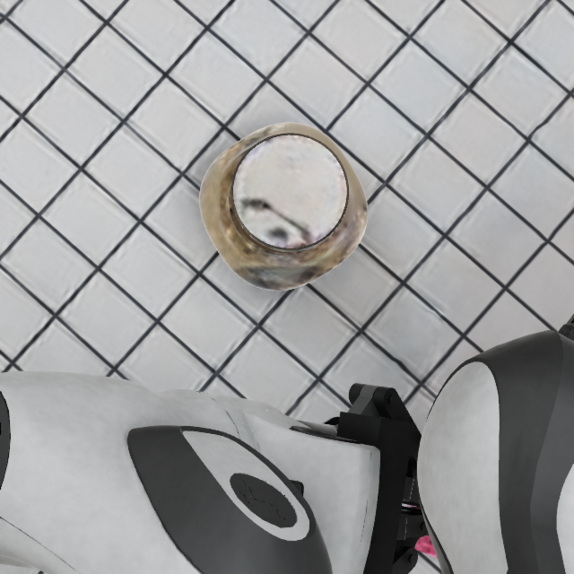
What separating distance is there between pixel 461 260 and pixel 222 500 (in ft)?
1.24

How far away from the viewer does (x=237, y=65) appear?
3.348ft

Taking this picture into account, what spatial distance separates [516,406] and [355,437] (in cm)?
16.6

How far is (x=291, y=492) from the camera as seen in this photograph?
2.344ft

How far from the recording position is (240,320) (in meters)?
1.01

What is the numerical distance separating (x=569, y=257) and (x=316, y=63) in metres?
0.19

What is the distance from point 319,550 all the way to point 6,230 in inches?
15.50

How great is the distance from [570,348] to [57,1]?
481mm

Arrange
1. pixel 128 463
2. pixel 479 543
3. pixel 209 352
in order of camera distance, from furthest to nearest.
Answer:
pixel 209 352 → pixel 128 463 → pixel 479 543

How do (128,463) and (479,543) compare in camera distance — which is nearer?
(479,543)

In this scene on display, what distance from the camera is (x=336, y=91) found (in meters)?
1.02

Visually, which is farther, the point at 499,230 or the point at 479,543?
the point at 499,230

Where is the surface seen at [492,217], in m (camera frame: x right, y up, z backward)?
(0.122, 0.041, -1.015)

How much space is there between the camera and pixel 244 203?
3.052 feet

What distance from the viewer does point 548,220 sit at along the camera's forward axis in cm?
101.5

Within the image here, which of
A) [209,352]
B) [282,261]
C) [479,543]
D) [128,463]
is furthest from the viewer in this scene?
[209,352]

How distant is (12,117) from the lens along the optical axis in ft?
3.34

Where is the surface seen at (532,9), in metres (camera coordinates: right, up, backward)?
(0.147, 0.166, -1.022)

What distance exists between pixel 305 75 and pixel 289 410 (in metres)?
0.20

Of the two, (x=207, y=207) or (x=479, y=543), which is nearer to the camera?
(x=479, y=543)

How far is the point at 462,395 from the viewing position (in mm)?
663

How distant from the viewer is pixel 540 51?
1.02m

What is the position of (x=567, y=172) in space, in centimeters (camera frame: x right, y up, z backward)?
(16.7, 6.8, -101.7)
